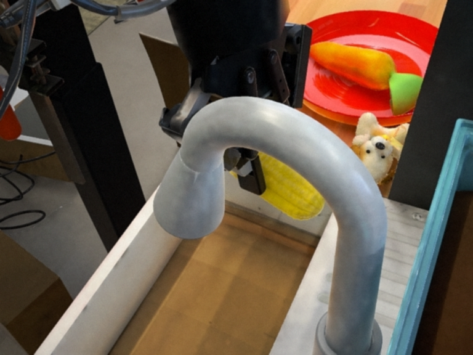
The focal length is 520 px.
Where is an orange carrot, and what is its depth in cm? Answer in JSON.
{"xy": [378, 66], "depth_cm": 48.9}
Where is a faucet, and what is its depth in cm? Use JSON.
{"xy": [358, 277], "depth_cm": 21.8}
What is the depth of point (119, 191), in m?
0.785
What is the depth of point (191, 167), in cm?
23.2
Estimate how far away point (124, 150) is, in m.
0.768
